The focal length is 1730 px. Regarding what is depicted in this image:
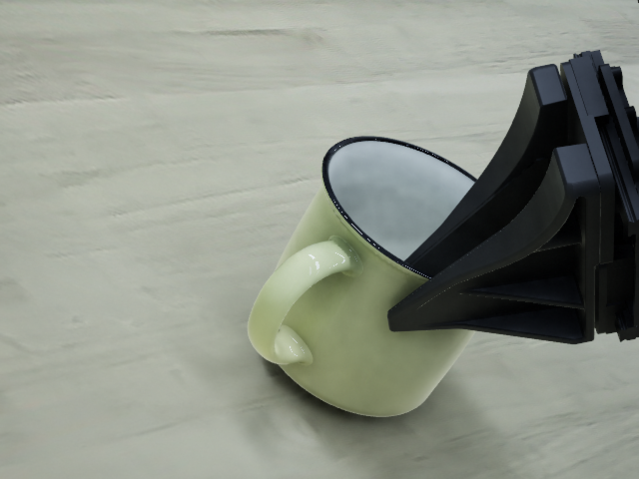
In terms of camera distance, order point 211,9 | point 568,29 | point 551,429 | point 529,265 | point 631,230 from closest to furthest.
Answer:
point 631,230 < point 529,265 < point 551,429 < point 211,9 < point 568,29

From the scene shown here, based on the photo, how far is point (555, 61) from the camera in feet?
3.58

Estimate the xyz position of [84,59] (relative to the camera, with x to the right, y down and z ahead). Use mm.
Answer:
(-118, -90, 868)

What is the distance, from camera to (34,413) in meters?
0.66

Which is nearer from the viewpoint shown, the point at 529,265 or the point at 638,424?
the point at 529,265

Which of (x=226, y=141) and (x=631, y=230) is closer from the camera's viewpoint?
(x=631, y=230)

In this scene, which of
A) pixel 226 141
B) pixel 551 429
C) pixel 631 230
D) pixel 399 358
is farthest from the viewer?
pixel 226 141

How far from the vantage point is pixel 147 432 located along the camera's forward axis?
0.68 metres

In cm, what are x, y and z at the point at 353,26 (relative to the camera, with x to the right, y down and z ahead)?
(2.0, -12.5, 101.5)

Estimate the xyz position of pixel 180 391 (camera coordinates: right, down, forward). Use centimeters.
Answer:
(-5.7, 6.2, 70.4)

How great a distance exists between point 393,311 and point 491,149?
0.987 ft

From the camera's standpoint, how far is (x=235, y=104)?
2.932ft

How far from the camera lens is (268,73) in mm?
932

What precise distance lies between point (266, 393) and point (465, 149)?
10.91 inches

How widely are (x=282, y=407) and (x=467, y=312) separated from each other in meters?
0.09

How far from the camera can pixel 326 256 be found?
0.68 metres

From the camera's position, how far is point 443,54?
3.393 ft

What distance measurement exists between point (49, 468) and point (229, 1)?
403mm

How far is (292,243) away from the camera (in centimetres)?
72.8

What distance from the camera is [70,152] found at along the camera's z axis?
80.2cm

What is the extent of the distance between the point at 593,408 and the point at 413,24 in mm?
323

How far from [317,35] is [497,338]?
0.25 meters
